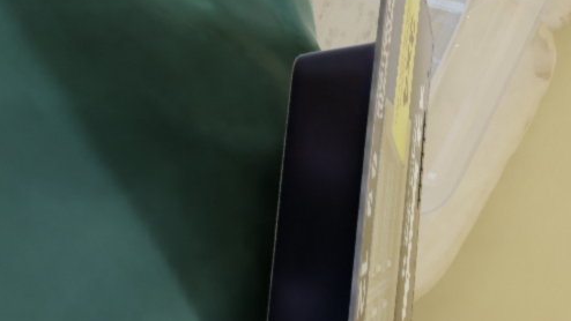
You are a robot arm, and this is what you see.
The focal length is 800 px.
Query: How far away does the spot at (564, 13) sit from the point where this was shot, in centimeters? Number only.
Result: 169.9
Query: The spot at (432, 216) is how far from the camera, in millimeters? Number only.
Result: 1597
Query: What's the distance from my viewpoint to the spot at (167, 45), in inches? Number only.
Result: 7.5
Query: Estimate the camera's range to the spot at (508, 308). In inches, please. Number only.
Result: 79.5
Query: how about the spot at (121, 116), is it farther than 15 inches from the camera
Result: nope
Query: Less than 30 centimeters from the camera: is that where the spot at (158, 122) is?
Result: yep
